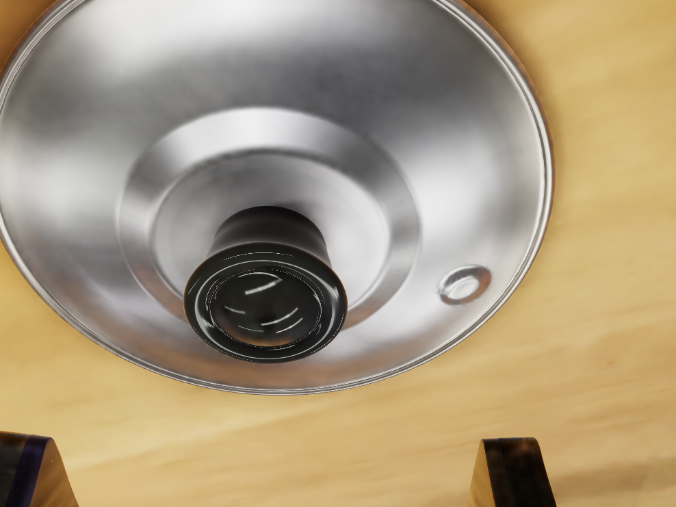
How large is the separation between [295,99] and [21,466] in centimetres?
6.2

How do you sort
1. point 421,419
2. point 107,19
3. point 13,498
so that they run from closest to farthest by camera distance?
point 13,498 < point 107,19 < point 421,419

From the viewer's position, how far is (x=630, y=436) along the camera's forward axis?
196mm

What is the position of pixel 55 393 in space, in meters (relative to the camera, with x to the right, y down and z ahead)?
(-0.063, 0.031, 0.182)

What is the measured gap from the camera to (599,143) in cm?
14.0

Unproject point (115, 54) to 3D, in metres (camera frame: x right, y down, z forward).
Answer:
(-0.032, -0.028, 0.118)

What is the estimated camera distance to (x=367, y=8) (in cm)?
11.5

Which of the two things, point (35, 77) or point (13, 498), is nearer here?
point (13, 498)

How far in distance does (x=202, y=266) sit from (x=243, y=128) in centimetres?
2.1

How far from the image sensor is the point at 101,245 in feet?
0.45

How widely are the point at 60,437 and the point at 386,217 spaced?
4.22 inches

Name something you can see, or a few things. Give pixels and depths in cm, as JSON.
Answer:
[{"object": "silver kettle lid", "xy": [391, 213], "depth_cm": 13.2}]

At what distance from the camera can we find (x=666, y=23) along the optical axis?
0.13 metres

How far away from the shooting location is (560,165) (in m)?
0.14

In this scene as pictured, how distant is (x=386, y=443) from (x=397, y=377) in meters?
0.03

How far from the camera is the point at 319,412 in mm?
187

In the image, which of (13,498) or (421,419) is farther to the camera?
(421,419)

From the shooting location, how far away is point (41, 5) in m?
0.12
